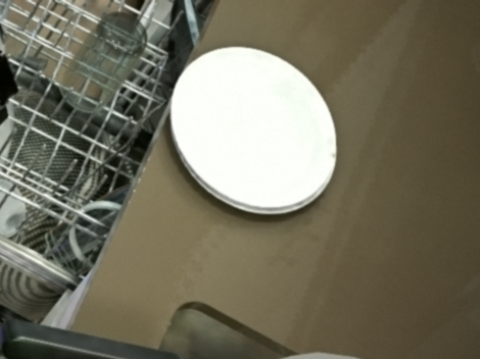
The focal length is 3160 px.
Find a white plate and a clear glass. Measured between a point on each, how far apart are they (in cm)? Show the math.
White plate: pixel (227, 93), depth ≈ 355.9 cm
Clear glass: pixel (121, 50), depth ≈ 376.6 cm
Difference across the image ≈ 13.2 cm
Depth difference = 376.6 − 355.9 = 20.7 cm
Total distance = √(difference across the image² + depth difference²) = √(13.2² + 20.7²) = 24.6 cm
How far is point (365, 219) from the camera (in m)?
3.57
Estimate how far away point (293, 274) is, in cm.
350.3
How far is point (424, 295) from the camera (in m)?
3.55
